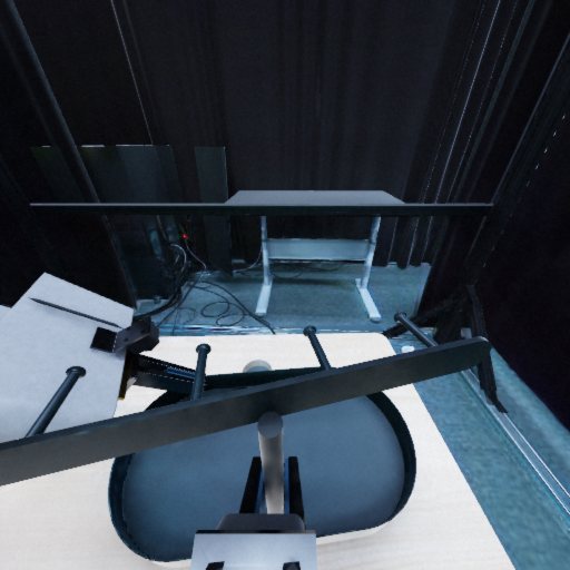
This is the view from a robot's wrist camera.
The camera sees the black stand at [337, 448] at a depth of 0.25 m.
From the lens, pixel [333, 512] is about 0.20 m away.
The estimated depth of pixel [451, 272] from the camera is 1.17 m.
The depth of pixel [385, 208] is 0.91 m.
